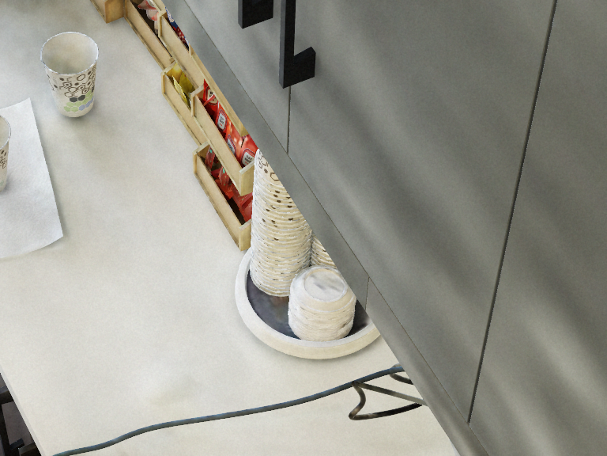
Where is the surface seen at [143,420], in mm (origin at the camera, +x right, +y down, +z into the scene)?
(-218, 263, 2388)

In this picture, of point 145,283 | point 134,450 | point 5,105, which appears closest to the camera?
point 134,450

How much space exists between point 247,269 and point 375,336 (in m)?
0.21

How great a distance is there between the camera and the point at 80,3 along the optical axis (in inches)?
112.39

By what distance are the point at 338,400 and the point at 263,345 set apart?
13.7cm

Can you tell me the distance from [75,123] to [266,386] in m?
0.56

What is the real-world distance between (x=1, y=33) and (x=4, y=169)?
0.33 metres

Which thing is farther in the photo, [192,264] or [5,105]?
[5,105]

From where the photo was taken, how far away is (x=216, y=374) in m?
2.44

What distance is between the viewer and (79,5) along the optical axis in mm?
2851

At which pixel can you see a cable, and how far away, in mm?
(168, 423), 2269 mm

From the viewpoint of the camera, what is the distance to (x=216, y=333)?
97.50 inches

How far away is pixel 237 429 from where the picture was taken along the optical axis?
2.38 metres

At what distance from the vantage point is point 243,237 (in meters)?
2.54

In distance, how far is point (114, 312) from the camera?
2.49 meters

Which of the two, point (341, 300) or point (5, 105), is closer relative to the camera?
point (341, 300)

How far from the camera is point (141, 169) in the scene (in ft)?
8.70

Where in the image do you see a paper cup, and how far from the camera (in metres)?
[71, 92], 2.649 metres

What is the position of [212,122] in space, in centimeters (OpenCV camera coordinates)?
(-12.9, -14.9, 247.3)
